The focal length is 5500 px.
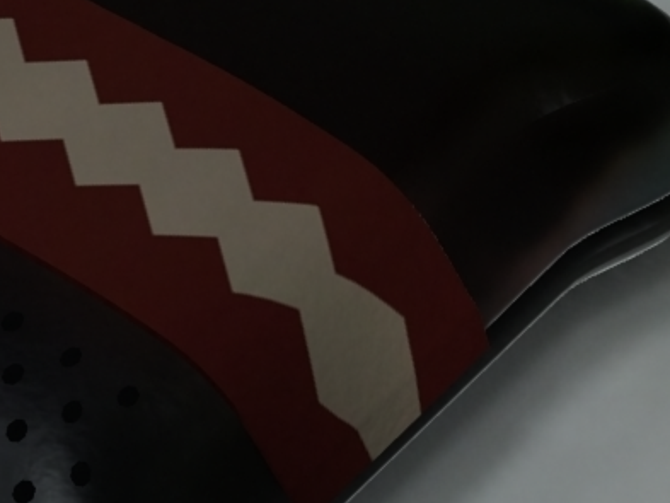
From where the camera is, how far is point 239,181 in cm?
47.3

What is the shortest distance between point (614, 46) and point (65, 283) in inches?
2.13

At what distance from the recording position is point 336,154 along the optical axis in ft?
1.555

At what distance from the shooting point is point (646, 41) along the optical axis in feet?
1.596

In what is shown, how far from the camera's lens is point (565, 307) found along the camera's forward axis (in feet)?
1.640

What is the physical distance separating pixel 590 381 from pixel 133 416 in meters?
0.051

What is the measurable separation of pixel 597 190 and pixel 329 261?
0.028m

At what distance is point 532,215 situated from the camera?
48.1 centimetres

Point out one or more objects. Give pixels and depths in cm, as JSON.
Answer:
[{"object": "striped wallet", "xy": [24, 268], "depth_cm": 47.1}]

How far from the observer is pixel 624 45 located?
0.485 m

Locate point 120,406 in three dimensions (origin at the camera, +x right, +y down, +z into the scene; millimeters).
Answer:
(-18, 13, 462)

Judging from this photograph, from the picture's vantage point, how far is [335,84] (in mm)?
479

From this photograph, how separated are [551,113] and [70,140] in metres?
0.042

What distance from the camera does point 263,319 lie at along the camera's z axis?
1.530 feet

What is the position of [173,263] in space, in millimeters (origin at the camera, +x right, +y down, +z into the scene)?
(-14, 1, 468)
